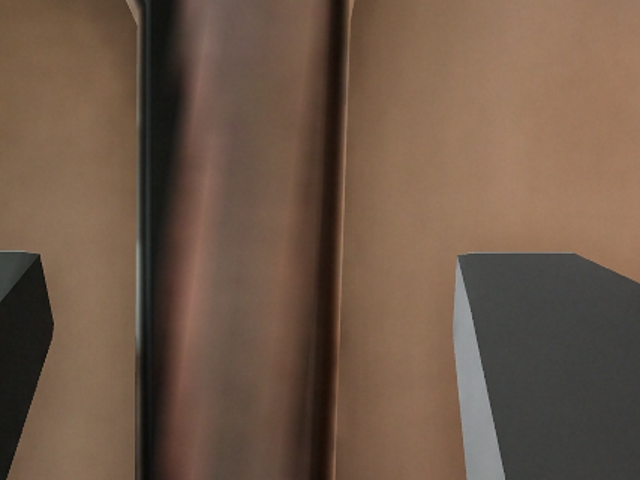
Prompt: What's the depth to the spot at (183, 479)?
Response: 73 mm

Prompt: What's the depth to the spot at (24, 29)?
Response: 128 mm

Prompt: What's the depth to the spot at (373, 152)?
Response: 122 mm

